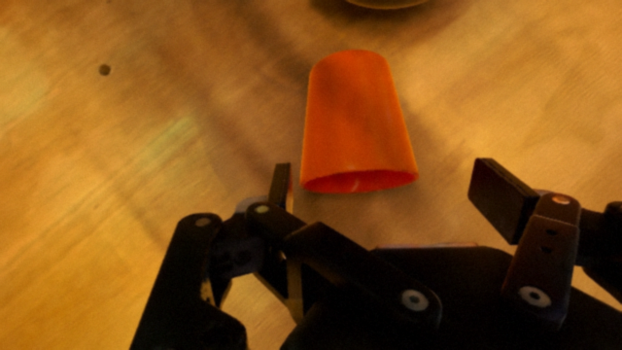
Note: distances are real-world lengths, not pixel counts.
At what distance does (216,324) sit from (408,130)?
228mm

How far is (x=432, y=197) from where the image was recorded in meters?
0.261

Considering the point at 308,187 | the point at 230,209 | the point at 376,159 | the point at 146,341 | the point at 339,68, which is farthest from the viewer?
the point at 230,209

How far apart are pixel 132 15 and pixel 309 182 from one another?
20.1 centimetres

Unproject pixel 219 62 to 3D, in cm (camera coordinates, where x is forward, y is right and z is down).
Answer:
(27.0, -7.4, -9.0)

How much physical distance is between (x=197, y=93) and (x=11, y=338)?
23.0cm

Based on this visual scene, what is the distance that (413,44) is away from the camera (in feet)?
0.894

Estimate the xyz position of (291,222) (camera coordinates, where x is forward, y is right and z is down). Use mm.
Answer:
(103, -6, 15)

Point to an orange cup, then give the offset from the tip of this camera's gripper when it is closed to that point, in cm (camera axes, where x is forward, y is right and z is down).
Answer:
[367, 116], offset (2.8, 0.0, -3.1)

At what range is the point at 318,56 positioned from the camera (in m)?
0.271

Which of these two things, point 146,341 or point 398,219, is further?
point 398,219

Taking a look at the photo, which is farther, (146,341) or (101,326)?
(101,326)

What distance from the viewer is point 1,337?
9.84 inches

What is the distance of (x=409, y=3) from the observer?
9.20 inches

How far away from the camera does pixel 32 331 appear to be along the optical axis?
25.0cm

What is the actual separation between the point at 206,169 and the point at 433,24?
217 mm

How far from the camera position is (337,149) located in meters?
0.193

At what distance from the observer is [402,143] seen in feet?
0.657
